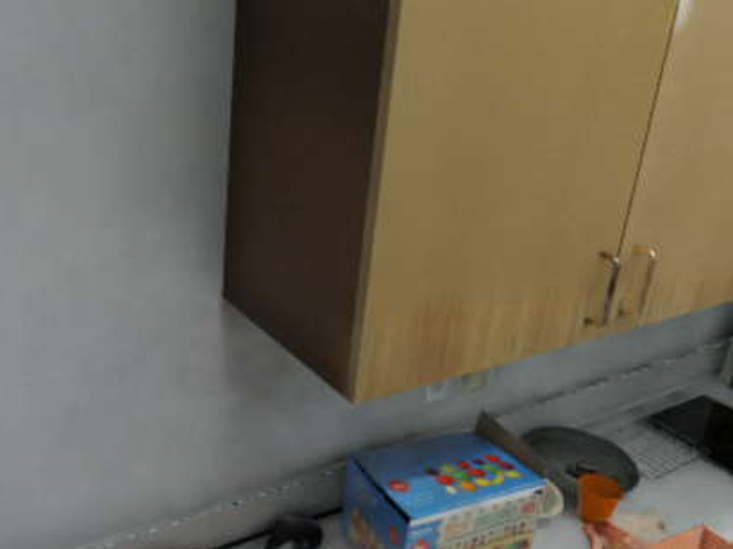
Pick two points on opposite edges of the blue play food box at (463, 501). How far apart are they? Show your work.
True size ≈ 36.9 cm
Edges: (348, 539), (545, 474)
Size in pixels = √((545 - 348)² + (539 - 474)²) = 207 px
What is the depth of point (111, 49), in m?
0.917
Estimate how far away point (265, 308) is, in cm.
100.5
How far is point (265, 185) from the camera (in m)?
0.967
